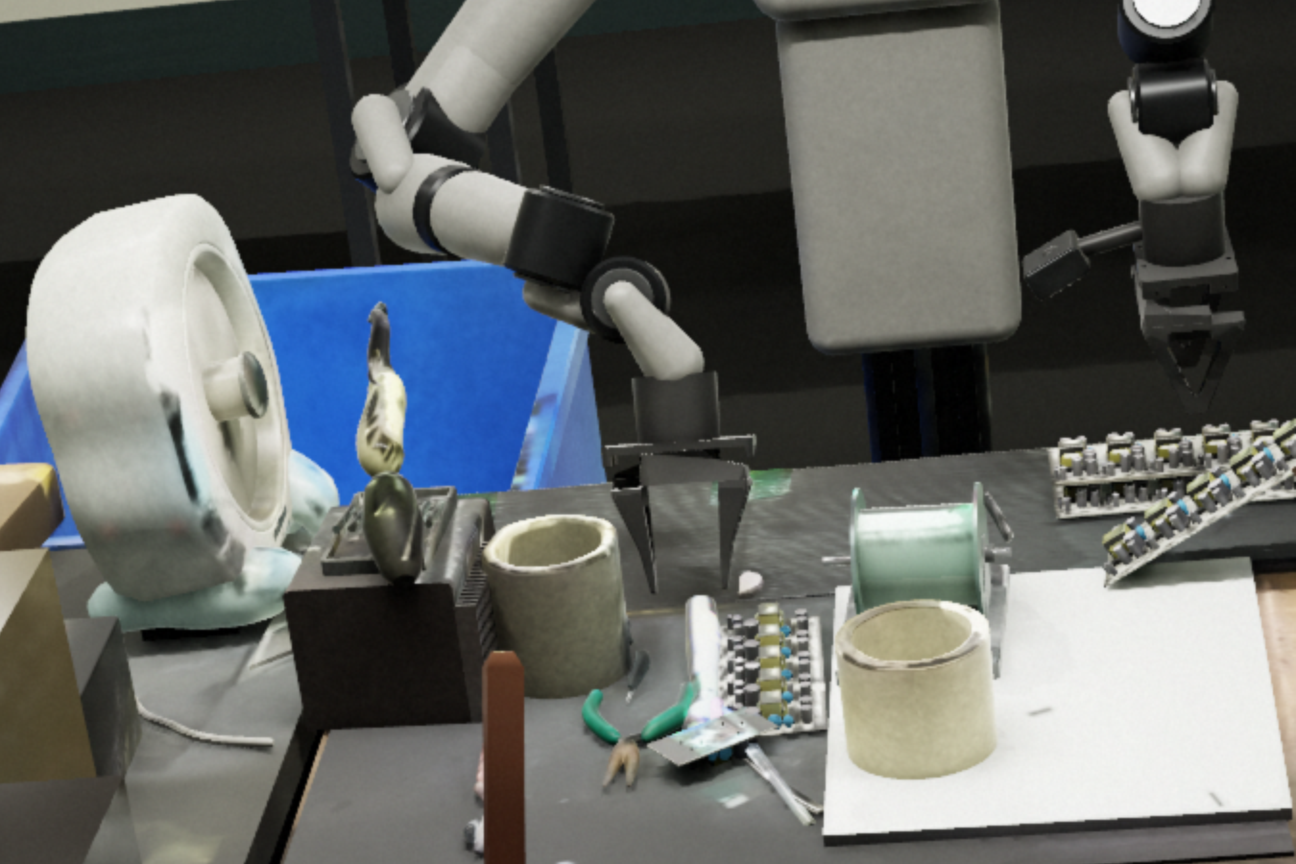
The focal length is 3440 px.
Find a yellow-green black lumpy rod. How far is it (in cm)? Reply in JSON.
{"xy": [373, 448], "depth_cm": 223.2}
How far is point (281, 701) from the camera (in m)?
2.31
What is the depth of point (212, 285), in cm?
247.5
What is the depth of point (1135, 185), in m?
2.33
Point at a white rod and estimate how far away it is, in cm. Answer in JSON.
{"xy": [703, 611], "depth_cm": 232.1}
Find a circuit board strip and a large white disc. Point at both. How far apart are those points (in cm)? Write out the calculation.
Circuit board strip: pixel (780, 667), depth ≈ 223.4 cm
Large white disc: pixel (133, 344), depth ≈ 228.3 cm
Gap in the image plane ≈ 47.8 cm
Depth gap = 228.3 - 223.4 = 4.9 cm
Straight-line distance = √(gap in the image plane² + depth gap²) = √(47.8² + 4.9²) = 48.1 cm
